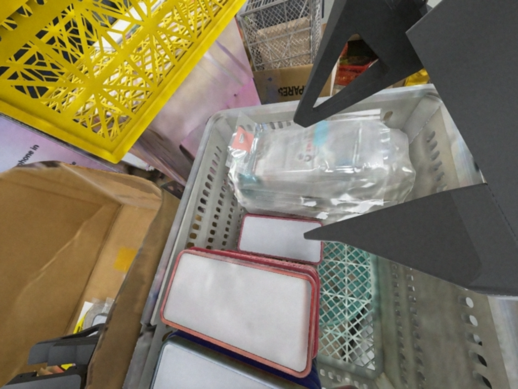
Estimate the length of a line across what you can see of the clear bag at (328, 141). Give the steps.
Real size: about 19.7 cm
Endpoints: (229, 143), (386, 141)
Size in the image = sqrt((386 - 229)^2 + (143 - 141)^2) = 157 px
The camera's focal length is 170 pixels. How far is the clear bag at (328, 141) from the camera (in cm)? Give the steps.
Distance from the camera = focal length * real size / size in the image = 170 * 19.7 / 157 = 21.3 cm
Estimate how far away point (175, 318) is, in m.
0.187
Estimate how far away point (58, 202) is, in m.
0.353
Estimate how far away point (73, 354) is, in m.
0.196
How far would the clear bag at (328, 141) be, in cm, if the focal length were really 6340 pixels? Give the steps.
Distance from the camera = focal length * real size / size in the image = 6340 * 19.7 / 157 = 795.5 cm
